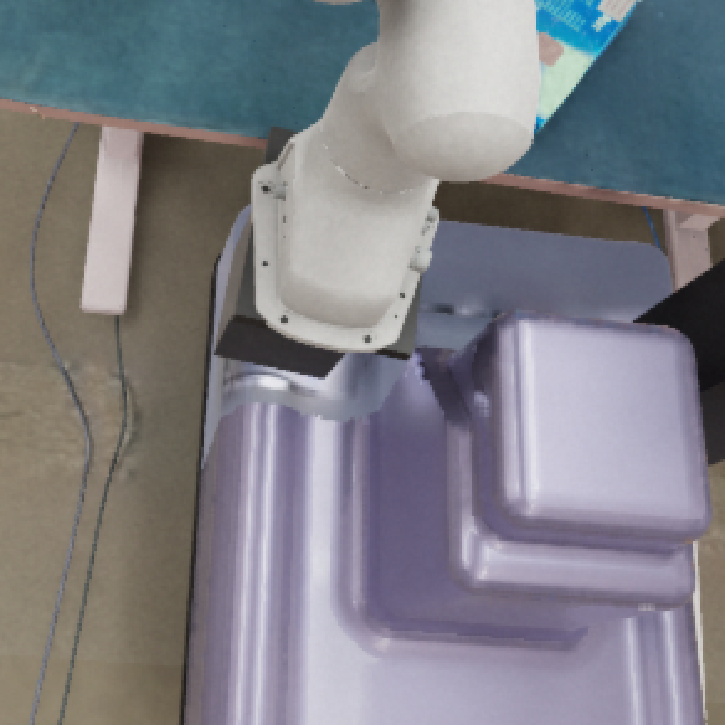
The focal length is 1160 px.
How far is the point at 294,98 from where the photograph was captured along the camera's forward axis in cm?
116.7

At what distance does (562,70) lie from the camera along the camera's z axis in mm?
1206

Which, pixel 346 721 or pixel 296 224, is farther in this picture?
pixel 346 721

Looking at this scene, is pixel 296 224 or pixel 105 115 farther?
pixel 105 115

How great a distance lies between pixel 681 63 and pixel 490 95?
24.91 inches

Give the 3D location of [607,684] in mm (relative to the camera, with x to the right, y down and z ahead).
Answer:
(281, 370, 1451)

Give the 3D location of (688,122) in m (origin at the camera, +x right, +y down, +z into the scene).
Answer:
(0.352, -0.262, 1.281)

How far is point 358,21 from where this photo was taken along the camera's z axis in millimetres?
1214

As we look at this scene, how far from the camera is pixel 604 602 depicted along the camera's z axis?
1167mm

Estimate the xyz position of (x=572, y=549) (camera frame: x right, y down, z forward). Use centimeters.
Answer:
(19.4, 17.2, 115.0)

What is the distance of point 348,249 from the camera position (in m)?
1.022

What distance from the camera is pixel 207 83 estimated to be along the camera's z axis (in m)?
1.146

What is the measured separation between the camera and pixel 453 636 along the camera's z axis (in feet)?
4.614

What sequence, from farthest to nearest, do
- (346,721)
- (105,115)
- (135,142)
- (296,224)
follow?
(135,142) → (346,721) → (105,115) → (296,224)

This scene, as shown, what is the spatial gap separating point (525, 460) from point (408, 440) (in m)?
0.237

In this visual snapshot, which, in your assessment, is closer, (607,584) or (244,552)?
(607,584)

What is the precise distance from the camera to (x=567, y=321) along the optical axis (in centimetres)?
114.2

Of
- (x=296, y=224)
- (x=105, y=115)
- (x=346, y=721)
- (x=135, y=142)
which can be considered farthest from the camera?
(x=135, y=142)

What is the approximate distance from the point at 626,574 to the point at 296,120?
1.772 ft

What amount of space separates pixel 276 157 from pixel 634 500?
457 mm

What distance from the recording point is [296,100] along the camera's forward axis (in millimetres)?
1167

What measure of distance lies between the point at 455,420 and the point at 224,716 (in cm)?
43.4

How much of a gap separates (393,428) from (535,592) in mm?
288
